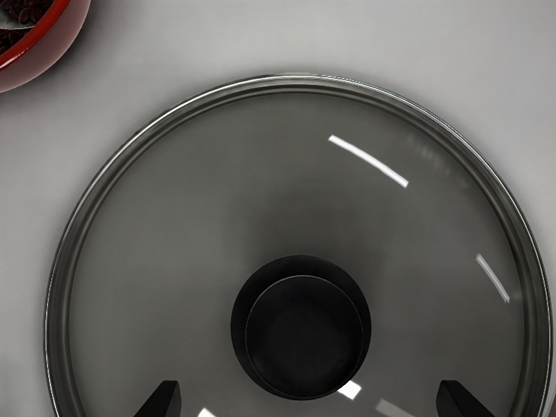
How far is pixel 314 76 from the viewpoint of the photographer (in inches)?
7.94

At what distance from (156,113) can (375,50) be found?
0.125 meters

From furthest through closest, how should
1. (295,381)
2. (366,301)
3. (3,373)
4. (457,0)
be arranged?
(457,0)
(3,373)
(366,301)
(295,381)

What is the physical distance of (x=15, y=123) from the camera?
8.34 inches

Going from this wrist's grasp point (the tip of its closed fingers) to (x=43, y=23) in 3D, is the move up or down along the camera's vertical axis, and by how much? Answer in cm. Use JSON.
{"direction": "up", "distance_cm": 12.5}

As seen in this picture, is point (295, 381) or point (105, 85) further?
point (105, 85)

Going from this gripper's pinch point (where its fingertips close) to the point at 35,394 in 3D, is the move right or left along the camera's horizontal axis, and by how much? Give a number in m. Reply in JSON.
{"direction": "left", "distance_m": 0.130}

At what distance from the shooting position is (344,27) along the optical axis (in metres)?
0.219

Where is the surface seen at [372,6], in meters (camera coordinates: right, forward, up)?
(0.053, 0.220, 0.113)

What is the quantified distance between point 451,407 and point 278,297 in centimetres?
6.6

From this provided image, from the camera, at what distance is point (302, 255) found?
17.1 centimetres

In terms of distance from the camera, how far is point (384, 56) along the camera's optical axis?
0.712 feet

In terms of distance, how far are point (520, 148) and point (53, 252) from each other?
253 mm

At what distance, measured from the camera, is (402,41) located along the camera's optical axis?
21.8cm

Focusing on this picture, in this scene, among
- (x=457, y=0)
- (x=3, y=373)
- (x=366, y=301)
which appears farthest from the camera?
(x=457, y=0)

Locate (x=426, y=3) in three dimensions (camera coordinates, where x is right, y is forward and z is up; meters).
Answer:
(0.083, 0.220, 0.115)

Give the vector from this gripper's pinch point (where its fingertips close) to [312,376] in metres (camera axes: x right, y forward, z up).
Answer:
(0.004, 0.032, -0.009)

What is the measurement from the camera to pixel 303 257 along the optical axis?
17.0 centimetres

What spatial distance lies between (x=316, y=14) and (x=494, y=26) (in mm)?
100

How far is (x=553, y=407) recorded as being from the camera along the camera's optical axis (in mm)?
918

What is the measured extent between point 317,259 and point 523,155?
13.2cm

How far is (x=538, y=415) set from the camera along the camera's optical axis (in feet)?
0.603

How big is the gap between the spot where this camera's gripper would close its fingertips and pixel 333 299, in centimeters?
4.2

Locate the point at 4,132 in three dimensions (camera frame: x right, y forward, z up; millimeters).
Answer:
(-147, 211, 41)

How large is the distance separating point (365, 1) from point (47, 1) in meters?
0.169

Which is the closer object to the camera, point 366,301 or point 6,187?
point 366,301

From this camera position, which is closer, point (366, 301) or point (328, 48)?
point (366, 301)
